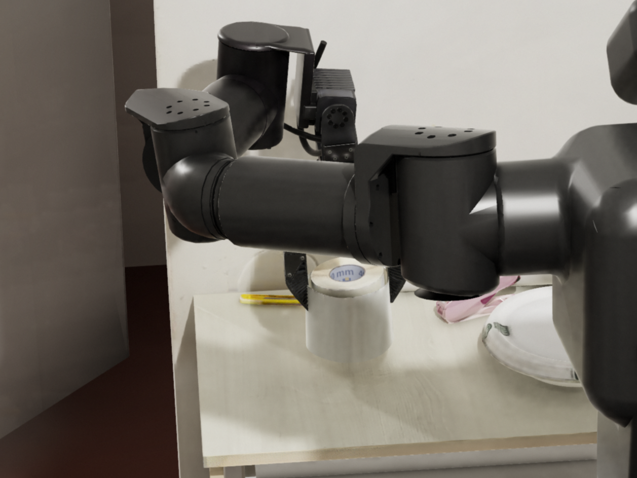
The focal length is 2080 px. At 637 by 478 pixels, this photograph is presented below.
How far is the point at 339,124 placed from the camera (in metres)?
2.193

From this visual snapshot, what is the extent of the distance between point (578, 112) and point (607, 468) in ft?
2.423

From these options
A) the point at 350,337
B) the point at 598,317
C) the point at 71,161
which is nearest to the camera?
the point at 598,317

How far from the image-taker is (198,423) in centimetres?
263.6

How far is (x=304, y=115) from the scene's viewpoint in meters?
2.200

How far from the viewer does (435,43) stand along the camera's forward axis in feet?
7.942

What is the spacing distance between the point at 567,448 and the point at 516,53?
470 mm

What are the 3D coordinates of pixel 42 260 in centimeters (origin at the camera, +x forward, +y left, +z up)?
(417.7, 55.5, -4.3)

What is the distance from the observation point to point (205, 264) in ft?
8.297

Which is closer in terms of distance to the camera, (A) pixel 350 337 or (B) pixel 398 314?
(A) pixel 350 337

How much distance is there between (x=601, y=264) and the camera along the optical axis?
5.510 feet

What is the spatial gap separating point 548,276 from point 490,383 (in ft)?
0.790

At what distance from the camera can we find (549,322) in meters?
2.385

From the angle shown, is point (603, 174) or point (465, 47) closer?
point (603, 174)

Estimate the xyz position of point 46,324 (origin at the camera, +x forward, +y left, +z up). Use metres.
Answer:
(4.251, 0.556, -0.175)

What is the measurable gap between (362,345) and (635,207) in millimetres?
697

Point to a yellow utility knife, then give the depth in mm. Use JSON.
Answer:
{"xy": [261, 300], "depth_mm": 2516}

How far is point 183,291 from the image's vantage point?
100.20 inches
